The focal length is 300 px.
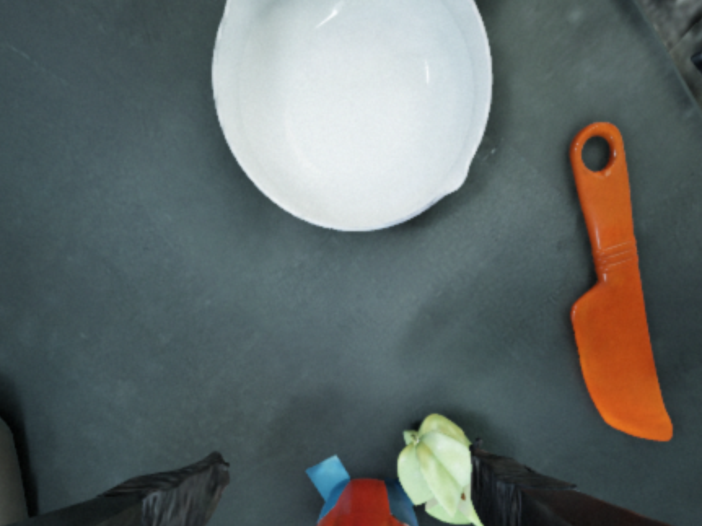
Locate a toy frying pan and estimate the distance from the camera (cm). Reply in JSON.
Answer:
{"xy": [383, 134], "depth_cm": 15.9}

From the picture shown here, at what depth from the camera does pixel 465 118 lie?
0.14m

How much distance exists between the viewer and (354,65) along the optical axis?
154 millimetres

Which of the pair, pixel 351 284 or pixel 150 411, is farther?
pixel 150 411

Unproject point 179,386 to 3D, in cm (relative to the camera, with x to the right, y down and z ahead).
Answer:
(-11.3, 8.4, 21.1)

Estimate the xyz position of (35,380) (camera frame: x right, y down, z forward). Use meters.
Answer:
(-0.214, 0.081, 0.224)

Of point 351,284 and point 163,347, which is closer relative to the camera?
point 351,284

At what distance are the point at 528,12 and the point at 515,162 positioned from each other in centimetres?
6.8

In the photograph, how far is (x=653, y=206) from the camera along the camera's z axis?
0.492 ft

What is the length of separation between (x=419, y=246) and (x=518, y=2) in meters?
0.13

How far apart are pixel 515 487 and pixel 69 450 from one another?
309 millimetres

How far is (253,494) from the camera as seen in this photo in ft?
0.73

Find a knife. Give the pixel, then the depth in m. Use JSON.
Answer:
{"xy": [619, 396], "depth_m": 0.171}

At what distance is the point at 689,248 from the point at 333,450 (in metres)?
0.25

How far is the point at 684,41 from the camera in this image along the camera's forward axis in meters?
0.14

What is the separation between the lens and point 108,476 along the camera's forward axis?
0.773 ft

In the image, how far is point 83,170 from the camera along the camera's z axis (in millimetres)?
186

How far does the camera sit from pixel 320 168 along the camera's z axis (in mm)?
166

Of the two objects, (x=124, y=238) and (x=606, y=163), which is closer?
(x=606, y=163)
